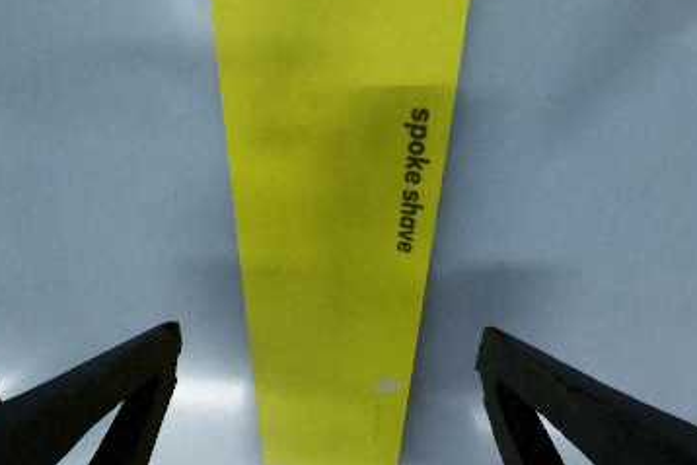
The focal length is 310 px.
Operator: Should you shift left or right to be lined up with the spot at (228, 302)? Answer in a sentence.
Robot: To reach the spot at (228, 302), the hand has to go left.
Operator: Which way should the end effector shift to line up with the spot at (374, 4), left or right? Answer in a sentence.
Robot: In this image, the spot at (374, 4) sits on the gripper's right.
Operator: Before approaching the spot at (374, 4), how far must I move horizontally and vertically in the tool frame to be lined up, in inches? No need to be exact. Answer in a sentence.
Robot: Aligning the claw with the spot at (374, 4) in the tool frame takes 1 in to the right and 4 in up.
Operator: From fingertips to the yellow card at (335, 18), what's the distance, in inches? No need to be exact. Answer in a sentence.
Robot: Distance from the claw tips to the yellow card at (335, 18) is estimated at 4 in.
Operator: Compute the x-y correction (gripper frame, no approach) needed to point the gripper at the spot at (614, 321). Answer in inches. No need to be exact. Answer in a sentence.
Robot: To center the spot at (614, 321) on the tool axis, the gripper moves 5 in to the right and 1 in down.
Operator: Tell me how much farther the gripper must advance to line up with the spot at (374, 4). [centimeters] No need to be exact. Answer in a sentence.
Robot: Depth-wise, along the approach, the spot at (374, 4) lies in front of the fingers by 4 cm.
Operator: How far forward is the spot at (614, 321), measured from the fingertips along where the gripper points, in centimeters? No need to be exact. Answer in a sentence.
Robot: Along the gripper's pointing direction, the spot at (614, 321) lies ahead of the fingertips by 4 cm.
